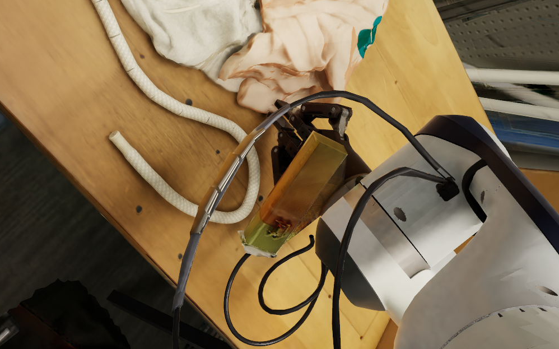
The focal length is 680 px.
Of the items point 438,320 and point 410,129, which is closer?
point 438,320

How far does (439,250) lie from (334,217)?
90mm

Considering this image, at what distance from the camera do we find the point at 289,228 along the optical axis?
68.4 centimetres

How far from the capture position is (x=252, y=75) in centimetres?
79.7

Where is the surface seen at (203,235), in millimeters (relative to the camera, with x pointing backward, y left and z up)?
(-796, 89, -71)

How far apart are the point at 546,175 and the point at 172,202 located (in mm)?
600

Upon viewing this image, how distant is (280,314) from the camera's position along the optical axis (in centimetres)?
65.4

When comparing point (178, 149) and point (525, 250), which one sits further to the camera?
point (178, 149)

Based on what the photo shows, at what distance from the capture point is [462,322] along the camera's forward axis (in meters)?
0.333

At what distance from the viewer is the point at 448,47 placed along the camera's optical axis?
42.96 inches

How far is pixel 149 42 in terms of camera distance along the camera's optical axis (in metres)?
0.727

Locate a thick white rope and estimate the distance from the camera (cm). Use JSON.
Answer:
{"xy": [177, 106], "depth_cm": 74.0}

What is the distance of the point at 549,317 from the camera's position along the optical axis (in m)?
0.320

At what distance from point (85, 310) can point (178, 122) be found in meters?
1.024

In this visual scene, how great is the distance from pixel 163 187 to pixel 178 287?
0.961 feet

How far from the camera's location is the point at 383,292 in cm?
56.4

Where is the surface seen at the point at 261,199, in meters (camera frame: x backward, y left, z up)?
(-0.851, 0.023, -0.031)

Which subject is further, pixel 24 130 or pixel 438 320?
pixel 24 130
